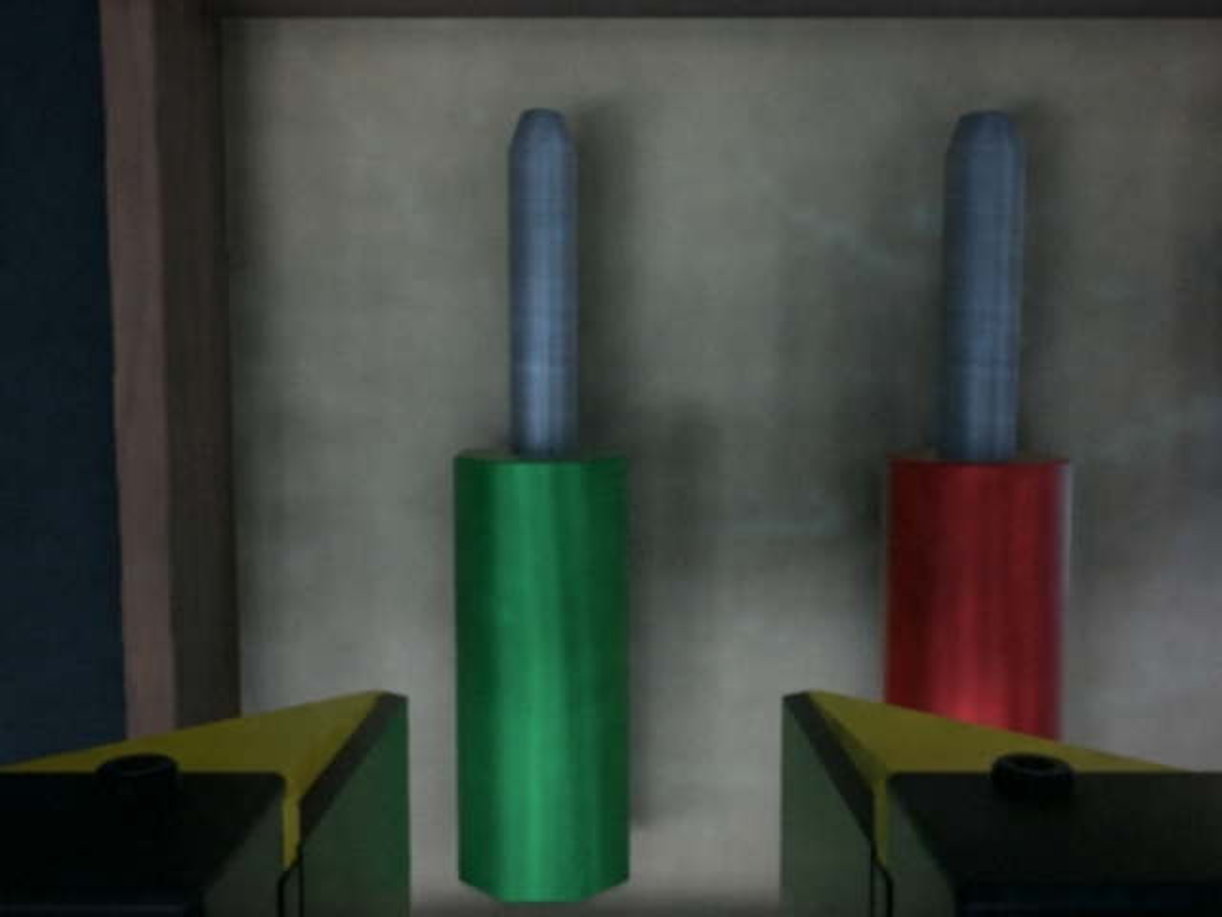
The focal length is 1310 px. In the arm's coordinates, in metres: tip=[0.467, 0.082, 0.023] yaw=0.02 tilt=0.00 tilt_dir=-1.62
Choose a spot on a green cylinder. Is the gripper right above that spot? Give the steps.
Green cylinder: pixel (569, 835)
Spot straight below the gripper: (589, 714)
Offset right in the picture ≈ -0.002 m
Offset up in the picture ≈ -0.013 m
Picture right, in the arm's axes = (cos(yaw), sin(yaw)) = (cos(0.02), sin(0.02)) = (1.000, 0.020)
Picture up, in the arm's axes = (-sin(yaw), cos(yaw)) = (-0.020, 1.000)
Move = offset right * picture right + offset up * picture up = -0.002 * (1.000, 0.020) + (-0.013) * (-0.020, 1.000) = (-0.002, -0.013) m
Target = tip + move = (0.467, 0.082) + (-0.002, -0.013) = (0.465, 0.069) m
Length of the move = sqrt((-0.002)^2 + (-0.013)^2) = 0.013 m
Lined up (within 0.02 m)? 0.013 < 0.02, so yes
